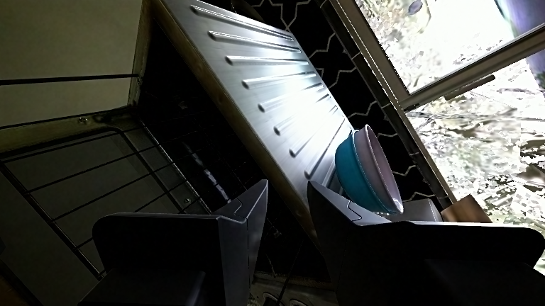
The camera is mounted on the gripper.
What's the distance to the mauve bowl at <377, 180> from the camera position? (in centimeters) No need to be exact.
About 17 centimeters from the camera.
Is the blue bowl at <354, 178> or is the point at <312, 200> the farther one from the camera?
Probably the blue bowl at <354, 178>.
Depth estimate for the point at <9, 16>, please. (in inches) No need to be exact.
About 10 inches from the camera.
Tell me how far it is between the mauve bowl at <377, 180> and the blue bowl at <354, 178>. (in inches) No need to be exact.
Close to 1 inch.
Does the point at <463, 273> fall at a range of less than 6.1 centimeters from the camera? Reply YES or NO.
YES.
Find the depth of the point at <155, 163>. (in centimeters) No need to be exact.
It's 25 centimeters away.
